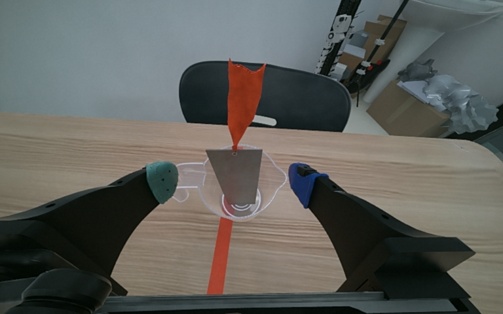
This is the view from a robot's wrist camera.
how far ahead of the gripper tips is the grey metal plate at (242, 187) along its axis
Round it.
3 cm.

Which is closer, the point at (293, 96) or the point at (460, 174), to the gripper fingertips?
The point at (293, 96).

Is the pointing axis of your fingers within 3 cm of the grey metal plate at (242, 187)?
No.

